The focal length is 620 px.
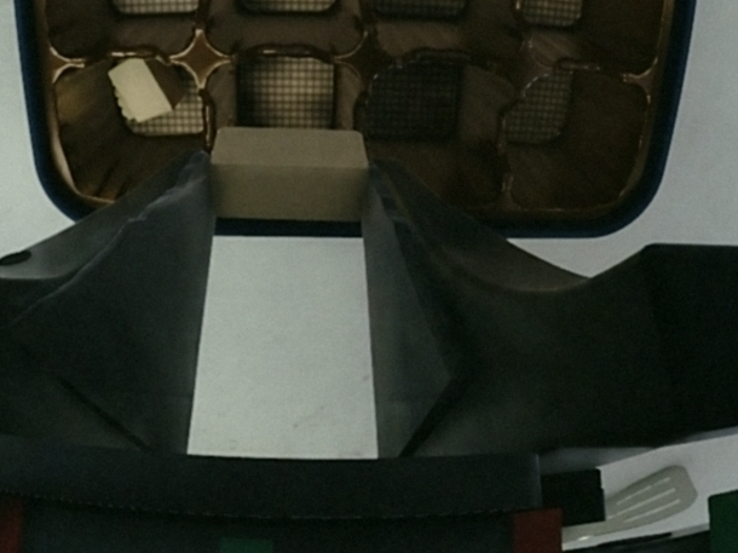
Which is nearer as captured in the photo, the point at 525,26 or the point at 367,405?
the point at 525,26

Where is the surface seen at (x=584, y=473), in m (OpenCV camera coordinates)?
(0.031, 0.028, 0.082)

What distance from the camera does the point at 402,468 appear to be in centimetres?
3.0

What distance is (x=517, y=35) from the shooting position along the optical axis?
0.157 m

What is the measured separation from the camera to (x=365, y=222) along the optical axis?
143 millimetres

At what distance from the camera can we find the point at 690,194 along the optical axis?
0.248 meters

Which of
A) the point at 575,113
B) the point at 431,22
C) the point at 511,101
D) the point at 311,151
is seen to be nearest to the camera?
the point at 311,151

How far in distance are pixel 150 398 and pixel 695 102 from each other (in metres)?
0.232

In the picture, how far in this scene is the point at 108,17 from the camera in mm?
175

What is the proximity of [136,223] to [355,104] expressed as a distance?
10.0 cm

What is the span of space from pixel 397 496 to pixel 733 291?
2.7 cm

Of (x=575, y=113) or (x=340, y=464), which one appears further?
(x=575, y=113)

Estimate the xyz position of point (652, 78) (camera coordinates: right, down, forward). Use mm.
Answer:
(85, -56, 163)

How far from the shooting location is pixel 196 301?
0.418ft

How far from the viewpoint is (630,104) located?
0.176 m

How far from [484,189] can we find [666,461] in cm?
26.7

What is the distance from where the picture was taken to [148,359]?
92 mm
